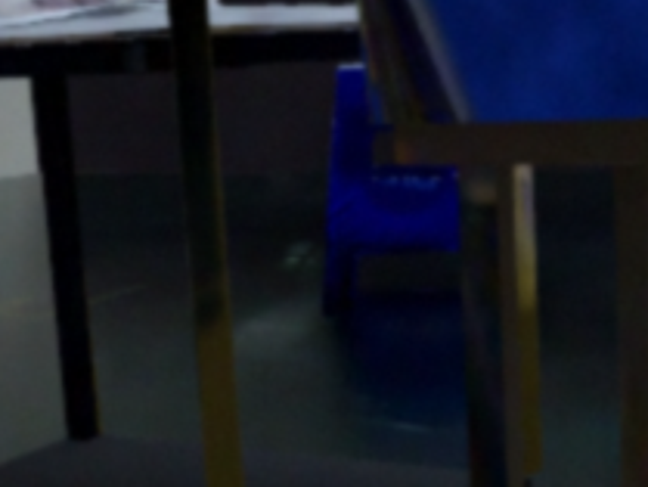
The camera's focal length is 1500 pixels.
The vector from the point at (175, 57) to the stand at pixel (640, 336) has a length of 0.55m.
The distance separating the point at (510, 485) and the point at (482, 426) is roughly 0.04m.
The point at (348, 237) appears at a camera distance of 2.86m.
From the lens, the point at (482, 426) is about 1.01m away.
